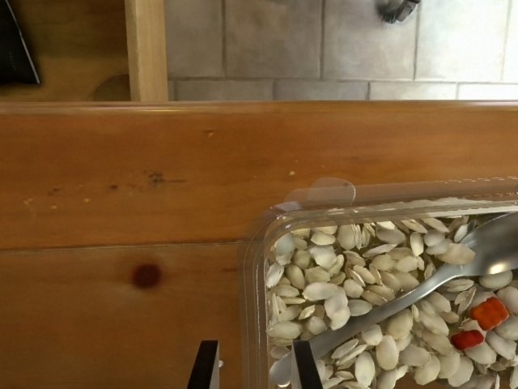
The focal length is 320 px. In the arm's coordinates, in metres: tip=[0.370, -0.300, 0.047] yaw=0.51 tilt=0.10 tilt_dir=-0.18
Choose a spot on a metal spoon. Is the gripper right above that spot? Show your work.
Metal spoon: pixel (495, 241)
Where the gripper would land: (255, 346)
Error right in the picture: about 0.135 m
Error up in the picture: about 0.034 m
Picture right, in the arm's axes = (cos(yaw), sin(yaw)) = (cos(0.51), sin(0.51)) = (0.873, 0.488)
Picture up, in the arm's axes = (-sin(yaw), cos(yaw)) = (-0.488, 0.873)
Move = error right * picture right + error up * picture up = 0.135 * (0.873, 0.488) + 0.034 * (-0.488, 0.873) = (0.101, 0.096) m
New position = tip + move = (0.370, -0.300) + (0.101, 0.096) = (0.471, -0.204) m
Distance to move = sqrt(0.101^2 + 0.096^2) = 0.139 m
Lined up (within 0.02 m)? 0.139 >= 0.02, so no
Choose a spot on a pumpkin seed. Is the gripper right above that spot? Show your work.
Pumpkin seed: pixel (360, 305)
Where the gripper would land: (255, 346)
Error right in the picture: about 0.061 m
Error up in the picture: about -0.002 m
Picture right, in the arm's axes = (cos(yaw), sin(yaw)) = (cos(0.51), sin(0.51)) = (0.873, 0.488)
Picture up, in the arm's axes = (-sin(yaw), cos(yaw)) = (-0.488, 0.873)
Move = error right * picture right + error up * picture up = 0.061 * (0.873, 0.488) + (-0.002) * (-0.488, 0.873) = (0.054, 0.028) m
New position = tip + move = (0.370, -0.300) + (0.054, 0.028) = (0.424, -0.272) m
Distance to move = sqrt(0.054^2 + 0.028^2) = 0.061 m
Lined up (within 0.02 m)? 0.061 >= 0.02, so no
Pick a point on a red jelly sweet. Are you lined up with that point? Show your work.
Red jelly sweet: pixel (473, 339)
Where the gripper would land: (255, 346)
Error right in the picture: about 0.120 m
Error up in the picture: about -0.018 m, after correcting for the viewing angle (in raw pixels, the point is above the landing spot)
Picture right, in the arm's axes = (cos(yaw), sin(yaw)) = (cos(0.51), sin(0.51)) = (0.873, 0.488)
Picture up, in the arm's axes = (-sin(yaw), cos(yaw)) = (-0.488, 0.873)
Move = error right * picture right + error up * picture up = 0.120 * (0.873, 0.488) + (-0.018) * (-0.488, 0.873) = (0.114, 0.043) m
New position = tip + move = (0.370, -0.300) + (0.114, 0.043) = (0.484, -0.257) m
Distance to move = sqrt(0.114^2 + 0.043^2) = 0.122 m
Lined up (within 0.02 m)? 0.122 >= 0.02, so no
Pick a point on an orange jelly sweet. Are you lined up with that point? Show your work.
Orange jelly sweet: pixel (495, 309)
Where the gripper would land: (255, 346)
Error right in the picture: about 0.132 m
Error up in the picture: about -0.001 m
Picture right, in the arm's axes = (cos(yaw), sin(yaw)) = (cos(0.51), sin(0.51)) = (0.873, 0.488)
Picture up, in the arm's axes = (-sin(yaw), cos(yaw)) = (-0.488, 0.873)
Move = error right * picture right + error up * picture up = 0.132 * (0.873, 0.488) + (-0.001) * (-0.488, 0.873) = (0.116, 0.064) m
New position = tip + move = (0.370, -0.300) + (0.116, 0.064) = (0.486, -0.236) m
Distance to move = sqrt(0.116^2 + 0.064^2) = 0.132 m
Lined up (within 0.02 m)? 0.132 >= 0.02, so no
